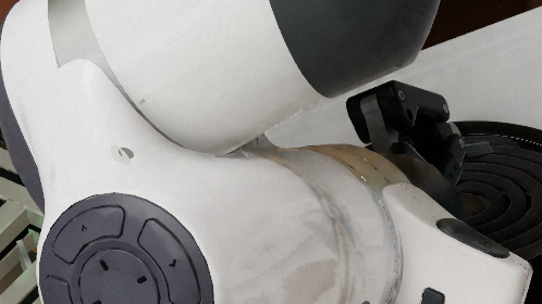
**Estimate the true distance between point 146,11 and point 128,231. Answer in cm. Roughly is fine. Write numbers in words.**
Eight centimetres.

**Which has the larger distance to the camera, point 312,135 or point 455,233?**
Point 312,135.

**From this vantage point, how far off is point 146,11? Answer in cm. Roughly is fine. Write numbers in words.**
Sixty-seven centimetres.

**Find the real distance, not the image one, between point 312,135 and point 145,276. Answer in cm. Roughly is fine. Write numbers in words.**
Forty-six centimetres.

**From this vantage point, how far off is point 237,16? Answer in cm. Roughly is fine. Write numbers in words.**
Sixty-five centimetres.

